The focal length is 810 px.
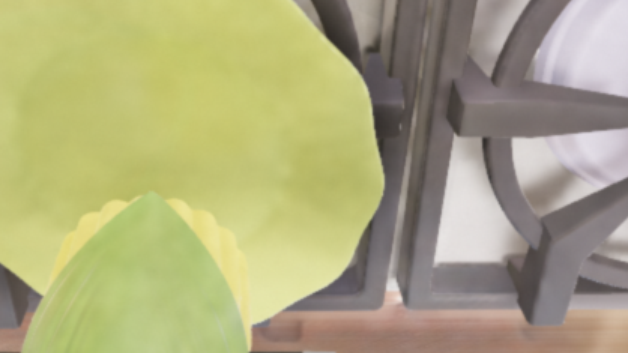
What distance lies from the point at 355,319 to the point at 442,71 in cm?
10.5

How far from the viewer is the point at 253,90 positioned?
0.521 feet

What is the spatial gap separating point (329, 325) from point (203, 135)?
0.11 metres

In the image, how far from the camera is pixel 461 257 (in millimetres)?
227

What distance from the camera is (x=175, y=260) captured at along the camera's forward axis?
0.404 ft

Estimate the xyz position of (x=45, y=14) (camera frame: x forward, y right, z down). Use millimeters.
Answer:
(148, -50, -30)

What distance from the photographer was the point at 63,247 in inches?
5.40

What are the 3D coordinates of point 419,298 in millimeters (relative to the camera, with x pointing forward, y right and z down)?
(221, 28, 32)

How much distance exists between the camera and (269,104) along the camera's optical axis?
160 mm

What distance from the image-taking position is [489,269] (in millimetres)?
229

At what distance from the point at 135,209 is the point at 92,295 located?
0.02 metres

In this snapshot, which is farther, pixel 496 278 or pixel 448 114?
pixel 496 278

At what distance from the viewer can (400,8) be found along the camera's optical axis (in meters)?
0.17

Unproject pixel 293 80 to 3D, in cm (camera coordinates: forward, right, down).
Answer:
(15.5, -0.4, -1.8)

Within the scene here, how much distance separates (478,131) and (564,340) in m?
0.12

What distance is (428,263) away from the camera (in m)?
0.21

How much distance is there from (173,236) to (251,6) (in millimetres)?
45

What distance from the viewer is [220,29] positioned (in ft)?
0.49

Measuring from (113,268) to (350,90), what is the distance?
0.06 metres
